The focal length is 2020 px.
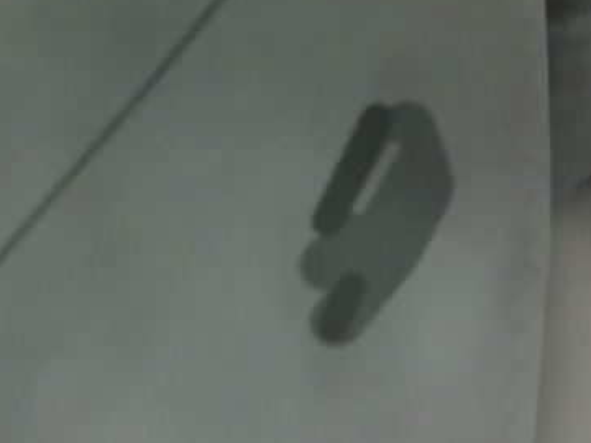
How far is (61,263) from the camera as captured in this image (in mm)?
165

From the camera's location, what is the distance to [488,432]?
0.571 feet

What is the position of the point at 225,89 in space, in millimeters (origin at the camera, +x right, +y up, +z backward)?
(-6, 11, -163)

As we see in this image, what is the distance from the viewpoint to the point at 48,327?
166 millimetres

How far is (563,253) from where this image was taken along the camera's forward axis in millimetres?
195

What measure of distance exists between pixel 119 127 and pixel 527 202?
1.35 inches

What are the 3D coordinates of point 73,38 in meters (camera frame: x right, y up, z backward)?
(-0.018, 0.015, -0.162)

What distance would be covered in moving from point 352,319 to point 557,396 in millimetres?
38

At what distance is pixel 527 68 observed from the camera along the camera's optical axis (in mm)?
166

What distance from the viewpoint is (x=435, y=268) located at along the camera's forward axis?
168 millimetres

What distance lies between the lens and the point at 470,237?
0.168 metres

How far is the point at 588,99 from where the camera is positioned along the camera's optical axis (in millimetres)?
178

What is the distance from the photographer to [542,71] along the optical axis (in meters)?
0.166

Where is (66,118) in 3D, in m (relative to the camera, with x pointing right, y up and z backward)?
(-0.018, 0.008, -0.163)
